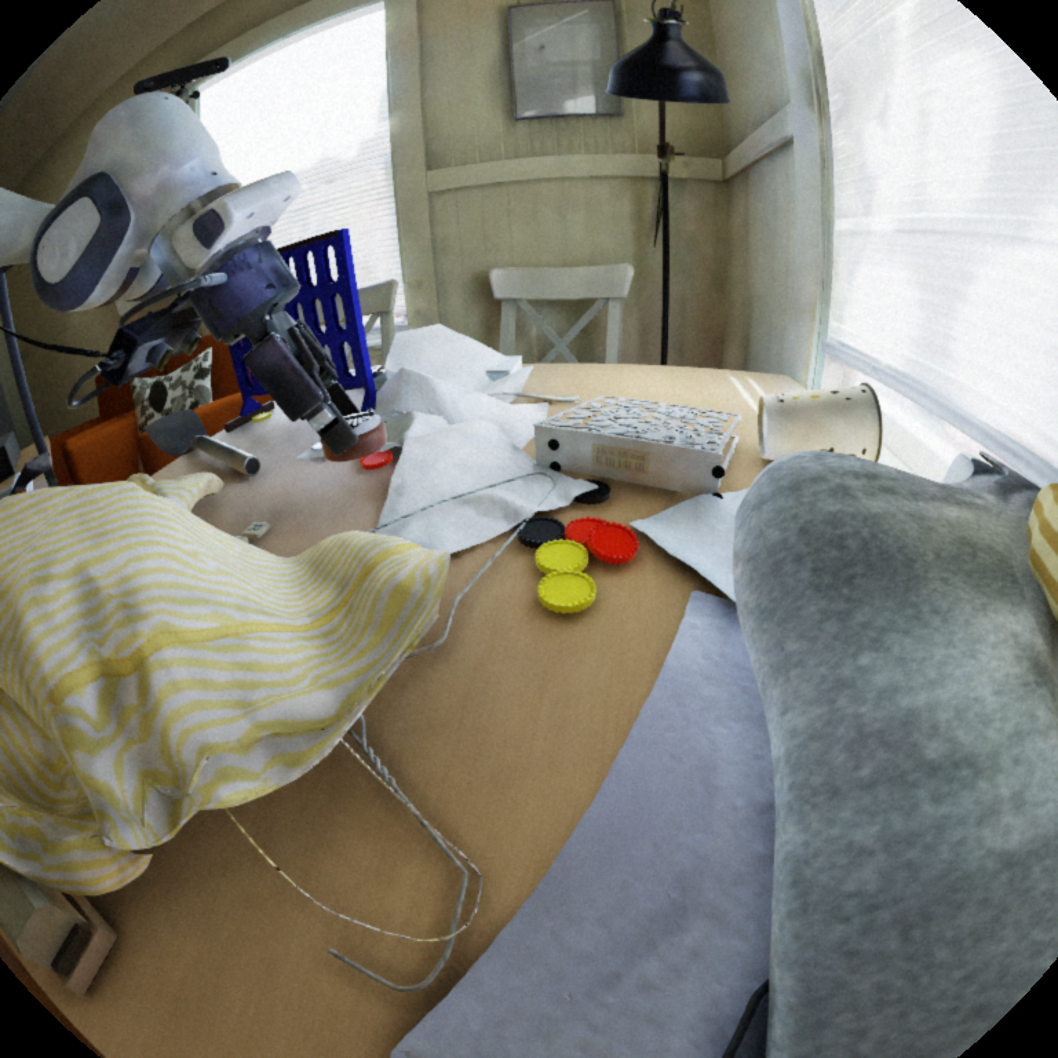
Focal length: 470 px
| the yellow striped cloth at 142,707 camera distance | 0.114 m |
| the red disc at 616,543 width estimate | 0.032 m |
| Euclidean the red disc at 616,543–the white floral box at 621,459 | 0.098 m |
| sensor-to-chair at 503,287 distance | 1.230 m |
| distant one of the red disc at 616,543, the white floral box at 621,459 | The white floral box |
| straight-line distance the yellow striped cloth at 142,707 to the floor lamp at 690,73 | 0.868 m |
